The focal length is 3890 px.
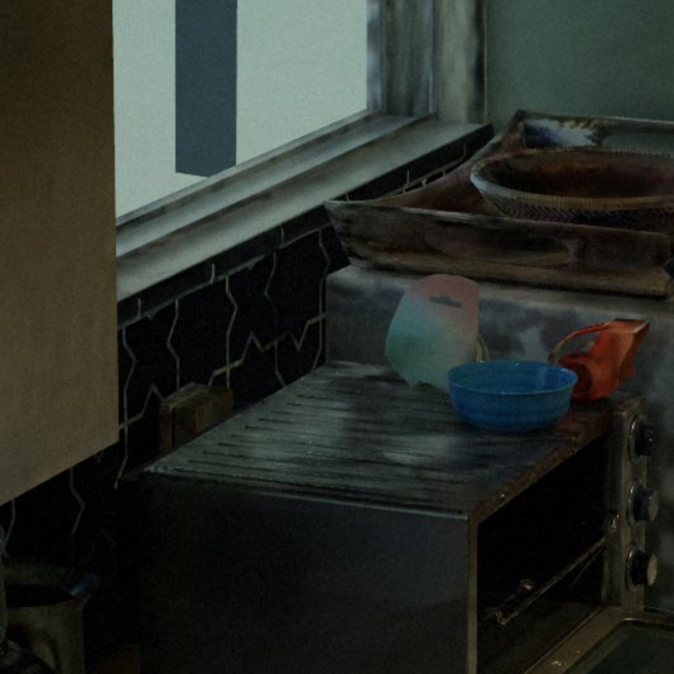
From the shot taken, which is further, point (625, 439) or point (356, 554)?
point (625, 439)

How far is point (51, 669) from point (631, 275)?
822 millimetres

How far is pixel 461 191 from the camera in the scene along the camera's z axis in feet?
13.03

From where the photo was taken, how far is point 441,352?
11.481ft

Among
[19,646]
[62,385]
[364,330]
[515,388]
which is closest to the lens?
[62,385]

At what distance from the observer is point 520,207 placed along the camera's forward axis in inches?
148.54

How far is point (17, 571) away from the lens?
10.625 feet

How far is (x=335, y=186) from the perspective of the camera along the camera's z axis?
397.7cm

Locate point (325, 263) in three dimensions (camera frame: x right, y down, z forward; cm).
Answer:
(-1.2, -7.4, 391.5)

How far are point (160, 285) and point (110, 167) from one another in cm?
93.4

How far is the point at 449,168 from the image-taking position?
4197 mm

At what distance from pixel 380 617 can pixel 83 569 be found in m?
0.25

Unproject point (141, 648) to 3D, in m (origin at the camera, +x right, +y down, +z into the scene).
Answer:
(-0.165, 0.263, 3.291)

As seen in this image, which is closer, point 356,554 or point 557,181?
point 356,554

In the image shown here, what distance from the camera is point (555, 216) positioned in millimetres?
3755

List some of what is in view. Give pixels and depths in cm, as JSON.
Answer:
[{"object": "blue bowl", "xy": [518, 386], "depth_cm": 345.0}, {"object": "orange-red tape dispenser", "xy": [614, 356], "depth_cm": 344.3}, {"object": "oven rack", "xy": [552, 582], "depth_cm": 329.7}]

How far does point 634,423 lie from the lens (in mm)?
3472

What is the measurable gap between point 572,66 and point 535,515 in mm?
875
